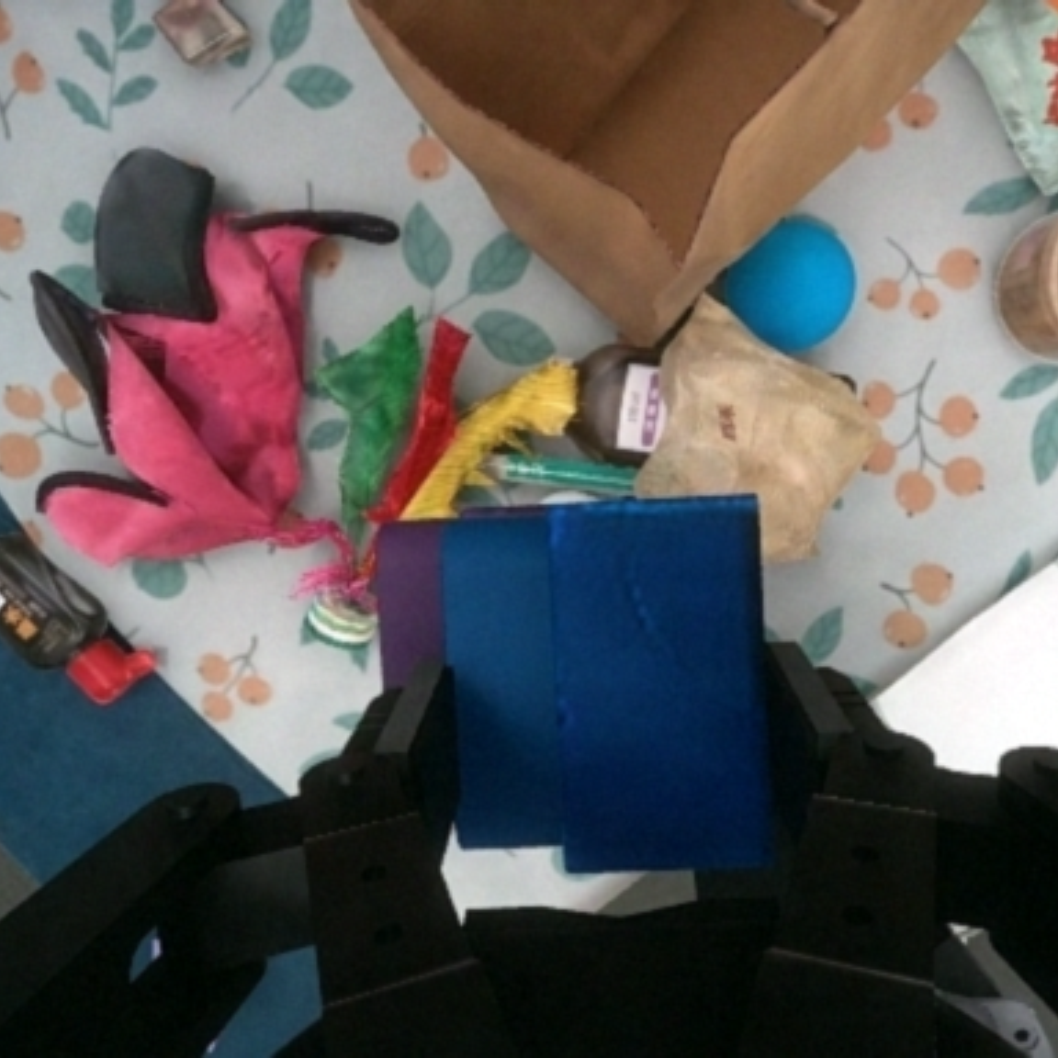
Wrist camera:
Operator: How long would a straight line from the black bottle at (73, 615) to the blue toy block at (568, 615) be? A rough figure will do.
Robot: 43 centimetres.
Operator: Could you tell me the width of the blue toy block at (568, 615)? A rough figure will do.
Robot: 5 centimetres.
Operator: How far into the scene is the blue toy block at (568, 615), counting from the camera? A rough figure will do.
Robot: 14 centimetres.
